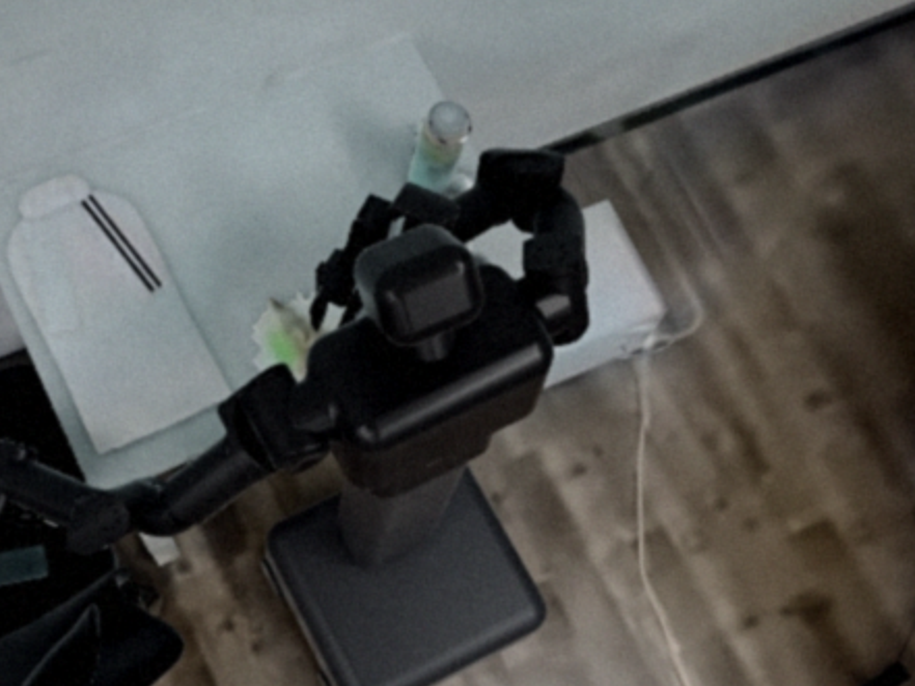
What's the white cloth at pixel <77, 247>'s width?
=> Close to 0.8 ft.
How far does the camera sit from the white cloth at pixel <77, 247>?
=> I'd estimate 7.3 ft.
